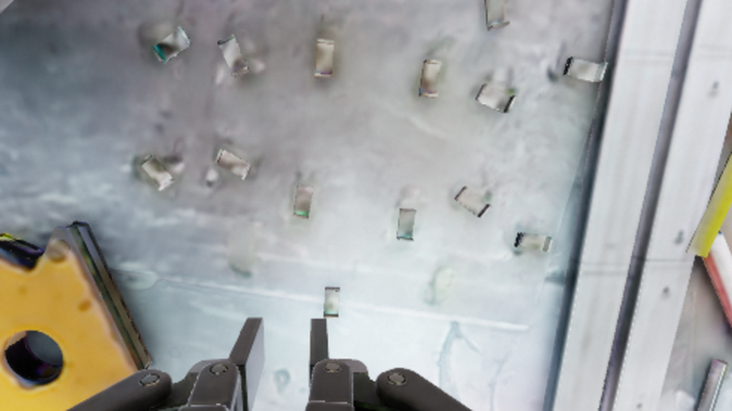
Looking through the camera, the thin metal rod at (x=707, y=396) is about 24 cm away.
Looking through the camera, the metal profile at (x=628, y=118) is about 20 cm away.
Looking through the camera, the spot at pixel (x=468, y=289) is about 21 cm away.
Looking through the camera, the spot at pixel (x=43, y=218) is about 17 cm away.
